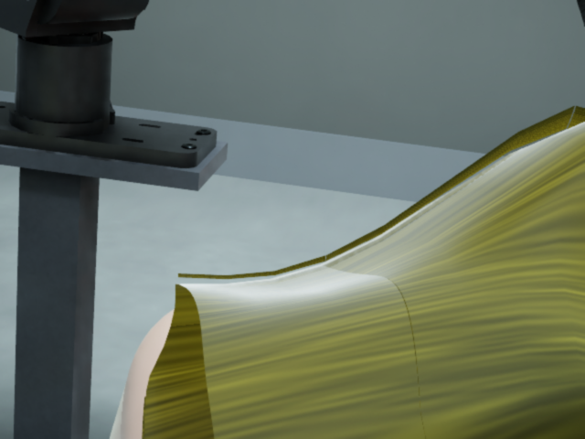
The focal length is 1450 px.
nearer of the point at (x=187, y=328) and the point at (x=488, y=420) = point at (x=488, y=420)
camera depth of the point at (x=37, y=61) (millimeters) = 921
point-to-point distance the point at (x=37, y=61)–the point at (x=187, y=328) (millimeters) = 543
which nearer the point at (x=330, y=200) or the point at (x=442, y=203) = point at (x=442, y=203)
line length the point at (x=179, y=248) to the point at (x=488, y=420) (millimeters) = 1679
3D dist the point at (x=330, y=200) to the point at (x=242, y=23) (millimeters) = 312
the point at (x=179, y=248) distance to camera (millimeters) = 1992
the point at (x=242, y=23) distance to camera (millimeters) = 2274
